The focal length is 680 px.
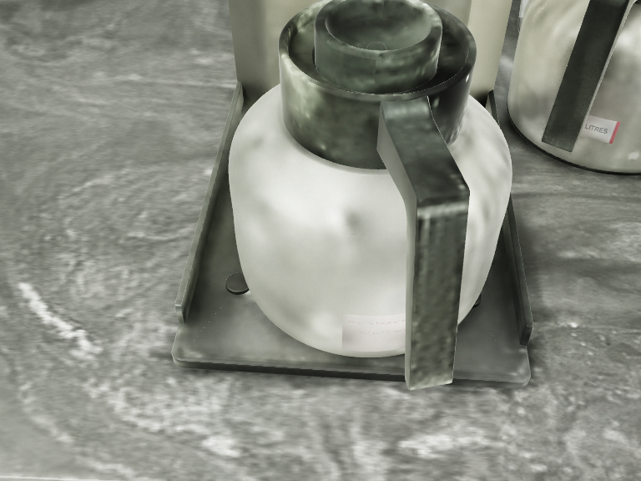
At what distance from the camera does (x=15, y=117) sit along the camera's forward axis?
60.1cm

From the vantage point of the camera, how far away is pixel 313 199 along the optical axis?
1.115 ft

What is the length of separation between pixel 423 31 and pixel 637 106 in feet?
0.756

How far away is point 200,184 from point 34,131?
169mm

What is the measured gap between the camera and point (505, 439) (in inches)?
15.03

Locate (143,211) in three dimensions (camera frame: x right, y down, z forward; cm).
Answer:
(-13.4, -2.2, 51.4)

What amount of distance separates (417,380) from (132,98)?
413mm

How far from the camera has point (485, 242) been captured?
366mm

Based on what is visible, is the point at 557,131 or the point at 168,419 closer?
the point at 168,419

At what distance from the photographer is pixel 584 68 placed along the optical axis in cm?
44.7

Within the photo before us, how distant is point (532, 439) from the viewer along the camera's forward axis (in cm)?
38.2

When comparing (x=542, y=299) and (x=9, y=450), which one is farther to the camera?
(x=542, y=299)

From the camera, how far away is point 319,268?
349 millimetres

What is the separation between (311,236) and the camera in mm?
340

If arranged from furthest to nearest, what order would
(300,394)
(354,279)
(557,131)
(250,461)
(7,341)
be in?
(557,131) > (7,341) > (300,394) > (250,461) > (354,279)

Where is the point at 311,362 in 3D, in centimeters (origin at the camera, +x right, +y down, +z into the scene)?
(-0.5, 7.3, 40.6)

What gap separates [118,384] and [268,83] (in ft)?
0.860
